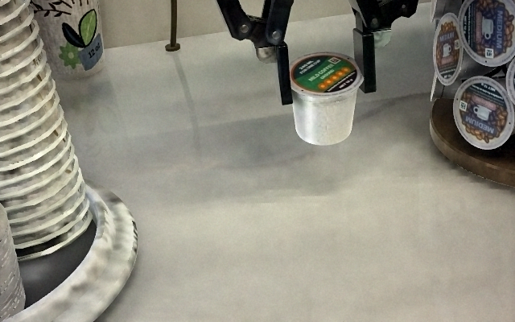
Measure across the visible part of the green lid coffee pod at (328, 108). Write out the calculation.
Actual span ≈ 6.0 cm
Endpoints: (324, 51), (332, 144)
Span in pixels = sqrt((332 - 324)^2 + (144 - 51)^2) = 93 px
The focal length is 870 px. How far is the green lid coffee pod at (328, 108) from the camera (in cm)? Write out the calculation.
Distance from the camera = focal length * actual span / span in pixels = 870 * 6.0 / 93 = 56.1 cm
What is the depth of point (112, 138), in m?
0.726
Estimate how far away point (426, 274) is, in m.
0.523
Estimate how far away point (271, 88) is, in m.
0.782
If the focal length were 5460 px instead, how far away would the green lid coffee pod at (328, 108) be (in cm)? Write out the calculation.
Distance from the camera = focal length * actual span / span in pixels = 5460 * 6.0 / 93 = 352.3 cm
